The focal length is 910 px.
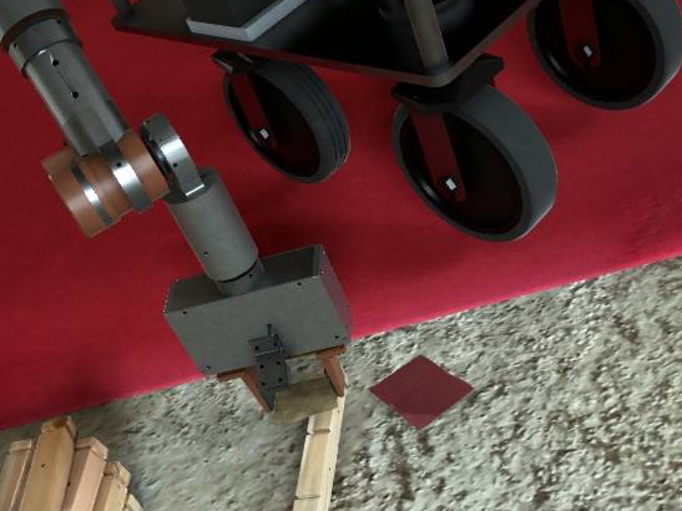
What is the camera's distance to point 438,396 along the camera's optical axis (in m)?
0.88

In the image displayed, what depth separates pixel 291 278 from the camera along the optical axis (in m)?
0.76

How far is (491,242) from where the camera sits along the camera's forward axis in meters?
1.02

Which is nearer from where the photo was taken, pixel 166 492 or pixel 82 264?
pixel 166 492

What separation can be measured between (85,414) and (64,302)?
0.759ft

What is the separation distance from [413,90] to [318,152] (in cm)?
25.4

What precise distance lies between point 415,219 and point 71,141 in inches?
20.07

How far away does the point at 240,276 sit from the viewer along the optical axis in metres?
0.78

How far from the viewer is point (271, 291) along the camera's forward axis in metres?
0.77

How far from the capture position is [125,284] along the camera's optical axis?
120.6cm

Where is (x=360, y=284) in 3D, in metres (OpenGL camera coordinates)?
(0.023, -0.034, -1.045)

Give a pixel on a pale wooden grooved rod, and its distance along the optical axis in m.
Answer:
[326,429], 0.867 m

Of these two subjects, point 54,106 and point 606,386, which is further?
point 606,386

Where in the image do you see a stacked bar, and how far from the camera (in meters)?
(92, 449), 0.883 meters

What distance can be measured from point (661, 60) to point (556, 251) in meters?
0.24

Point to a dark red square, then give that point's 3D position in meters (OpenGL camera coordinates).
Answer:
(429,386), at (0.087, -0.130, -0.895)

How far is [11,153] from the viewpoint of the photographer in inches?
64.79

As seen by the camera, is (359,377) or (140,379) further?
(140,379)

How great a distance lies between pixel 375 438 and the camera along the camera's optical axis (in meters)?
0.87

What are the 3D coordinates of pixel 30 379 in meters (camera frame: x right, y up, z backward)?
(-0.382, -0.153, -1.118)
